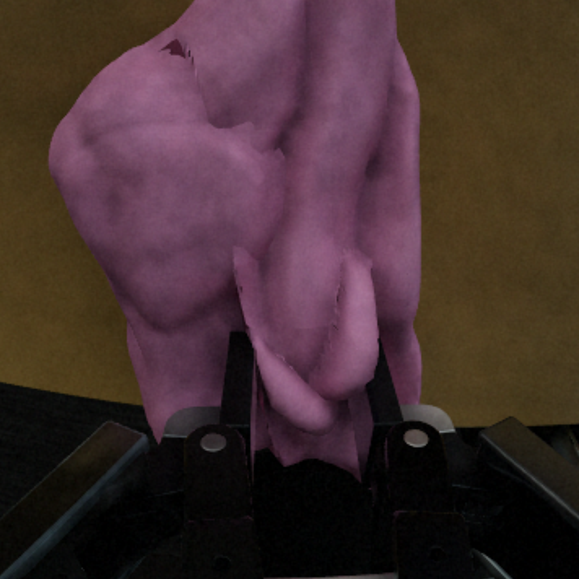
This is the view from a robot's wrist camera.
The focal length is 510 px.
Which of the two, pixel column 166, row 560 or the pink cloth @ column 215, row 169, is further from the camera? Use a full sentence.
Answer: Seen from the camera, of pixel column 166, row 560 and the pink cloth @ column 215, row 169 the further one is pixel column 166, row 560.
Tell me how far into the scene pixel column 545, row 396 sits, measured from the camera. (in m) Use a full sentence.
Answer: The camera sees pixel column 545, row 396 at a depth of 0.243m.
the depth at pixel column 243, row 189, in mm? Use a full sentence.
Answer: The distance from the camera to pixel column 243, row 189 is 107mm.
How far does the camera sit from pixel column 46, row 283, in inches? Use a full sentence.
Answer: The depth of pixel column 46, row 283 is 8.0in.
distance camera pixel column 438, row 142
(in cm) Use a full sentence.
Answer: The distance from the camera to pixel column 438, row 142 is 17.7cm.
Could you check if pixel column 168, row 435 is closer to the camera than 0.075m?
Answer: no
